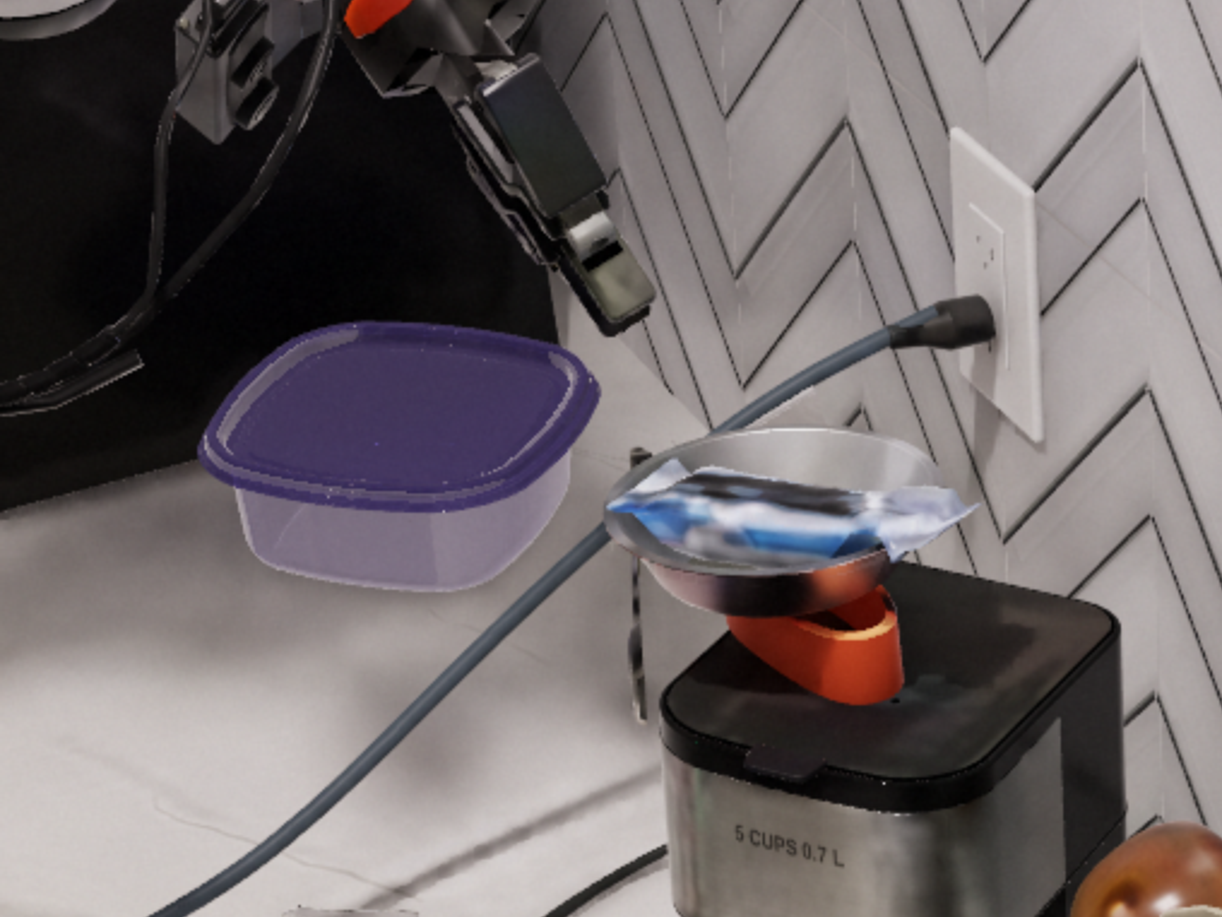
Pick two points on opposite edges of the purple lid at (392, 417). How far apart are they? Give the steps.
True size ≈ 18.6 cm
Edge pixels: (211, 417), (591, 417)
Size in the image = 591 - 211 = 380 px
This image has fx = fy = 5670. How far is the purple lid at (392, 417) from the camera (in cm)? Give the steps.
Depth = focal length × true size / size in the image = 5670 × 18.6 / 380 = 277.5 cm
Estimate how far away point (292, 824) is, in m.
2.422
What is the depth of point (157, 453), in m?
2.853
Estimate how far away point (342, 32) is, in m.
2.223
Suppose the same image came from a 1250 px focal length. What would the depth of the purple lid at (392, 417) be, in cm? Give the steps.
Depth = focal length × true size / size in the image = 1250 × 18.6 / 380 = 61.2 cm
